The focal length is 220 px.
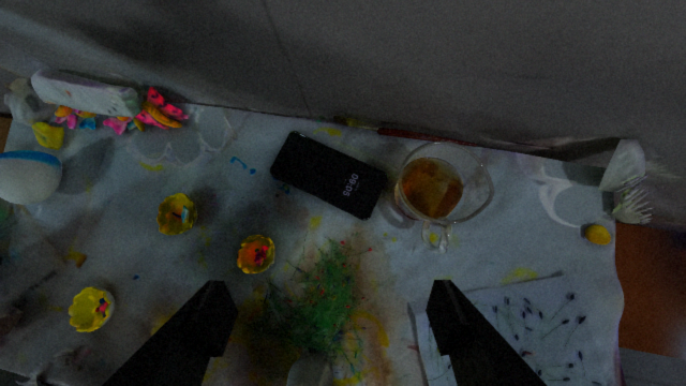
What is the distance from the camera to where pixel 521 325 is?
28.2 centimetres

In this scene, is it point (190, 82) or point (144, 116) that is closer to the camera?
point (190, 82)

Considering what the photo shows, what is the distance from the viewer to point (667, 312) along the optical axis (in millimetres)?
596

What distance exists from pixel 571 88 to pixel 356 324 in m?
0.355

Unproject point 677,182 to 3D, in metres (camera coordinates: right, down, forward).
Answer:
(0.566, -0.017, 0.376)

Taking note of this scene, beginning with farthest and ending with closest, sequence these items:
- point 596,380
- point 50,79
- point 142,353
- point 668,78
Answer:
point 50,79 > point 596,380 > point 668,78 > point 142,353

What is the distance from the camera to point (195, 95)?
0.357m

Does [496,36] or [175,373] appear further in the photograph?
[496,36]

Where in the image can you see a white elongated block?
[119,98]

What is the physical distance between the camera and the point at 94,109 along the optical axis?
1.122ft

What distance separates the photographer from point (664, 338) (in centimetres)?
58.7

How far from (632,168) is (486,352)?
37.7cm

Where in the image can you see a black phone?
(361, 188)

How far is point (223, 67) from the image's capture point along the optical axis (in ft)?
0.897

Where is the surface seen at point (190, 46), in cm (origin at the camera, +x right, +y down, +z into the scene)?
(-17.0, -16.3, 24.8)

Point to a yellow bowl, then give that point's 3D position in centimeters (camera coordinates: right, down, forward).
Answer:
[168,222], at (-25.8, 4.4, 33.0)

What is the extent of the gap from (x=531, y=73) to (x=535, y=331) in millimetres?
302

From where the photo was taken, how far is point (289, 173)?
0.331m

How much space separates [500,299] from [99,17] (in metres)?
0.558

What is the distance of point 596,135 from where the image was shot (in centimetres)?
28.5
